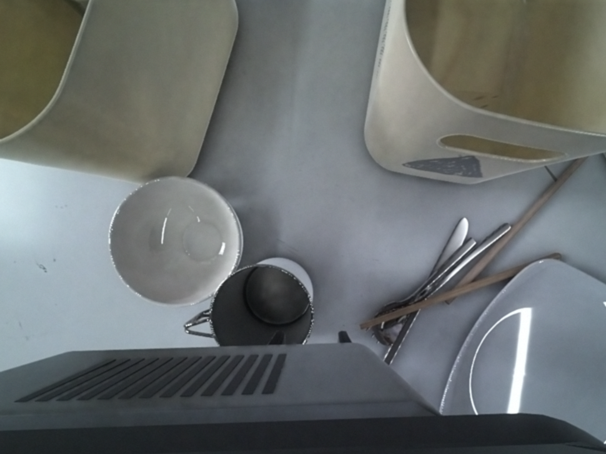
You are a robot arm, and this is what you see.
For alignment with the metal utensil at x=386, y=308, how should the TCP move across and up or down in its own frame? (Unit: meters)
0.081 meters right / 0.031 meters down
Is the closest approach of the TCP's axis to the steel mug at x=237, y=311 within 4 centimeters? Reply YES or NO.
NO
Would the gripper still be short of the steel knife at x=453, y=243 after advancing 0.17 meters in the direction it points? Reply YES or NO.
NO
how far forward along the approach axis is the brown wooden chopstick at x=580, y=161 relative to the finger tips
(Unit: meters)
0.131 meters
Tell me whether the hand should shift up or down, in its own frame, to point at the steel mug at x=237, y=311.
down
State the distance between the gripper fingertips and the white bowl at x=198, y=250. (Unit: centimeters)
16.7 centimeters
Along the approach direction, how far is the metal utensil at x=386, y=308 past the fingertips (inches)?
3.8 inches
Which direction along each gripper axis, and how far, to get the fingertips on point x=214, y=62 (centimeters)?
9.5 centimeters left / 21.8 centimeters up / 12.0 centimeters forward
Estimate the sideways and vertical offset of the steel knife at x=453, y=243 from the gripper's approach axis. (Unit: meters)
0.156 meters right / 0.040 meters up
